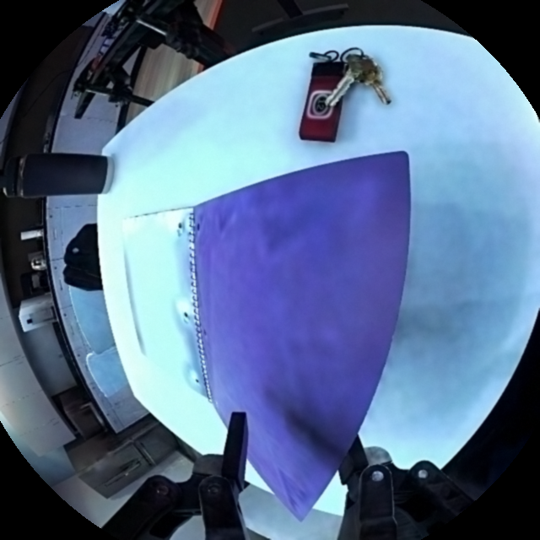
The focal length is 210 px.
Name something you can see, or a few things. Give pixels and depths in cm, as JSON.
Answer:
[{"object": "spiral notebook", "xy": [317, 305], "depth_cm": 7.0}, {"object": "keys", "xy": [329, 93], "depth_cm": 12.2}, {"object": "black flask", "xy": [67, 168], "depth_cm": 22.9}]

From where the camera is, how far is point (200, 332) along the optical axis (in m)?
0.23

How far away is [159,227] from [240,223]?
0.18 metres

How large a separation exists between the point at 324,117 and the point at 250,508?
110.6cm

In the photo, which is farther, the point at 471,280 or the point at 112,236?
the point at 112,236

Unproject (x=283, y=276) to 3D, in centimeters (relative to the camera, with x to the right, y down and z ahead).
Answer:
(0.6, 0.3, 8.5)

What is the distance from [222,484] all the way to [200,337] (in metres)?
0.20

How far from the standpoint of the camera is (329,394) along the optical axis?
0.222 ft

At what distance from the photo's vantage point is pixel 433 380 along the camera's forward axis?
0.13 meters

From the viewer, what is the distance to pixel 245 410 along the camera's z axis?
0.471 feet

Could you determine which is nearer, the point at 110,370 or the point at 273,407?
the point at 273,407

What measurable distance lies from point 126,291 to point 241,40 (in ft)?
5.42

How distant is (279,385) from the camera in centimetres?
9.6

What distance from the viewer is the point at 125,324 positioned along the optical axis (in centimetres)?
39.3

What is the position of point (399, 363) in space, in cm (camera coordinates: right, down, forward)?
(10.7, 7.7, 14.2)

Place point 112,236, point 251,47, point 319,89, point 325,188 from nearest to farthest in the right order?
point 325,188, point 319,89, point 112,236, point 251,47

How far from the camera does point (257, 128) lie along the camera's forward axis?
167 mm

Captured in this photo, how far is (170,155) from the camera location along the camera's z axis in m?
0.23
